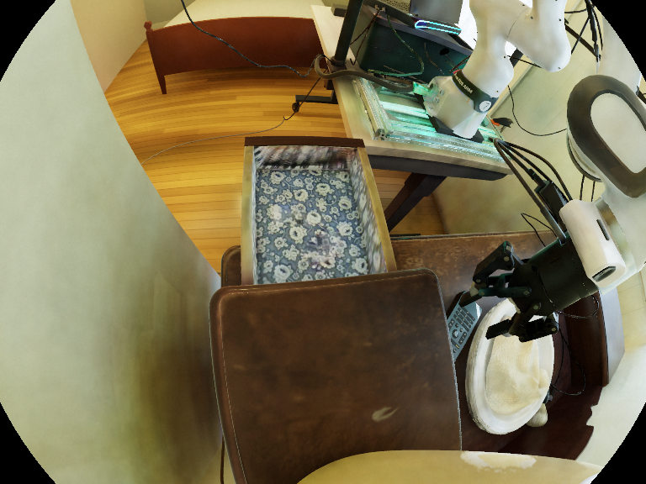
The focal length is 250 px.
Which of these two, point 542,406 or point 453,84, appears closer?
point 542,406

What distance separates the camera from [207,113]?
1.56m

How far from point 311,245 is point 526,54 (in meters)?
0.59

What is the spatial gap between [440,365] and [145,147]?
1.96 metres

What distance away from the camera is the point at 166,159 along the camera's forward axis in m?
1.35

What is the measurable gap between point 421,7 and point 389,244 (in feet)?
2.42

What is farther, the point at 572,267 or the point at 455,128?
the point at 455,128

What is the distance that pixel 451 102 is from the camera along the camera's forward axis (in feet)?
1.57

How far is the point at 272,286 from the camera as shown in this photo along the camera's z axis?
221mm

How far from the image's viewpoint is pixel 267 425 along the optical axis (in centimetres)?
16.7

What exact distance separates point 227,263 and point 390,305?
9.12 inches

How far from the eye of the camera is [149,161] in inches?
52.00

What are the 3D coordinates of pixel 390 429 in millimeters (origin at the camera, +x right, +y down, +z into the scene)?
(63, 176, 180)

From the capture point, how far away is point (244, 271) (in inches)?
9.87

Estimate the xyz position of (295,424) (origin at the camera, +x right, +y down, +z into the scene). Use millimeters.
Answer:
(-23, 156, 171)

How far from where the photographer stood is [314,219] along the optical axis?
35.0 cm

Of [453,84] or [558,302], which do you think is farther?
[453,84]

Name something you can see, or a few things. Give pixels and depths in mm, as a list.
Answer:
- white plates (468, 397): 297 mm
- cream cloth (518, 373): 282 mm
